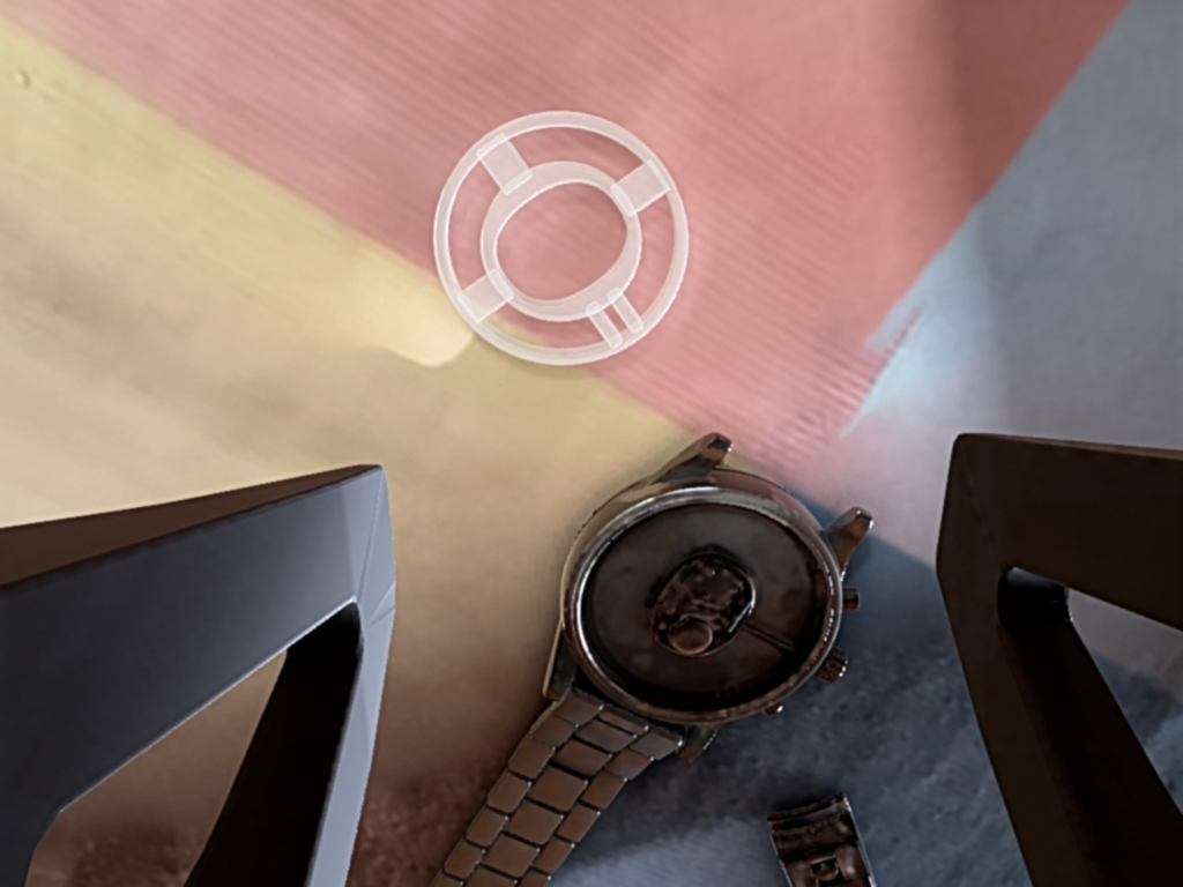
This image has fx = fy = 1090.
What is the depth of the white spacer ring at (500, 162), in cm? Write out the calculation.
Real size ≈ 3.6 cm
Opposite edges: (447, 181), (675, 295)
Apparent size = sqrt((675 - 447)^2 + (295 - 181)^2) = 255 px
Distance = focal length * real size / apparent size = 1090 * 3.6 / 255 = 15.4 cm
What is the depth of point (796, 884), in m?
0.192
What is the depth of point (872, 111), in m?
0.149
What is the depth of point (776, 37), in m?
0.145
